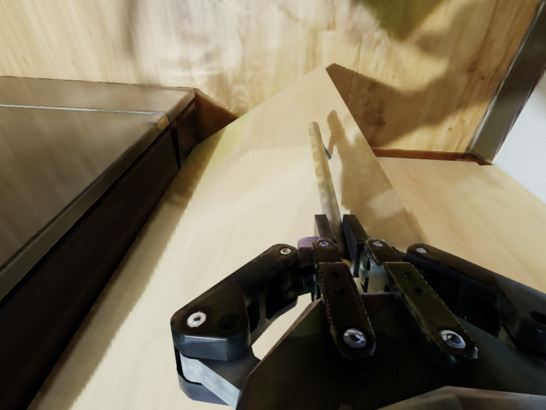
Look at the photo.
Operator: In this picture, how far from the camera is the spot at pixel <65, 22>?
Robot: 0.678 m
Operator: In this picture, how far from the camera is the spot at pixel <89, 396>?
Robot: 0.244 m
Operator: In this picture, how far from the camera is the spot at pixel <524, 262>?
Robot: 0.435 m
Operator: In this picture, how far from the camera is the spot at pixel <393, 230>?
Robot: 0.172 m
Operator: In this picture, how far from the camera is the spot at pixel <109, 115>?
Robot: 0.563 m
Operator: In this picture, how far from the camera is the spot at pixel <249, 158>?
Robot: 0.428 m
